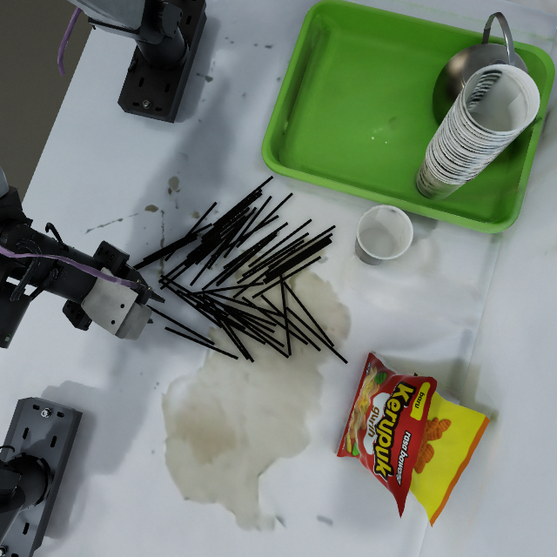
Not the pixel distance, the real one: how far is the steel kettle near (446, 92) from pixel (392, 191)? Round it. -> 15 cm
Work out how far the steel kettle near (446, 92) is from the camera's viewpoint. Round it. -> 58 cm
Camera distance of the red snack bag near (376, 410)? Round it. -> 52 cm
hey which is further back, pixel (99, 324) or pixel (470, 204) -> pixel (470, 204)
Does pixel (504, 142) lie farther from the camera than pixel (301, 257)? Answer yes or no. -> no
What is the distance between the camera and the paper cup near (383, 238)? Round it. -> 62 cm
